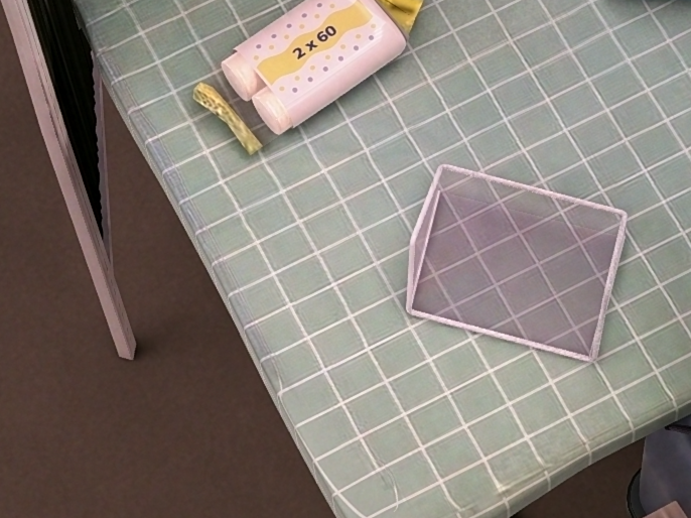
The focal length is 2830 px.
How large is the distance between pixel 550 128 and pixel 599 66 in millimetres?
86

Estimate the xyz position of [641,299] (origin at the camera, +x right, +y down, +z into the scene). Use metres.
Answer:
(0.289, 0.040, 2.763)

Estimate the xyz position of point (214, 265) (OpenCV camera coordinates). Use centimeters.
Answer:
(-13.0, 0.6, 280.2)

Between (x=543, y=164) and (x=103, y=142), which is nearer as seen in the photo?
(x=543, y=164)

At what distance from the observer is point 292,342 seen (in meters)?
2.76

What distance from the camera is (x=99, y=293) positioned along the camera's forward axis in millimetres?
3366

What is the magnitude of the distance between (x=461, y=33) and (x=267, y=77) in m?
0.21

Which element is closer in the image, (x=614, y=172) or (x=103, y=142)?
(x=614, y=172)

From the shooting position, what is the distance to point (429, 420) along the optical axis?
2725 millimetres

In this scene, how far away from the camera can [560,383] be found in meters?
2.73

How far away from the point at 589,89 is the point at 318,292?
0.35 m

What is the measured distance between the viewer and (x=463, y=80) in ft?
9.41

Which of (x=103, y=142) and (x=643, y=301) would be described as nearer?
(x=643, y=301)

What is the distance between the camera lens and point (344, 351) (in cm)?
275.8

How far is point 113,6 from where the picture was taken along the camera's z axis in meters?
2.92

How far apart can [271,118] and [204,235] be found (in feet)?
0.44

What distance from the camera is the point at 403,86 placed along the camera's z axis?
112.94 inches
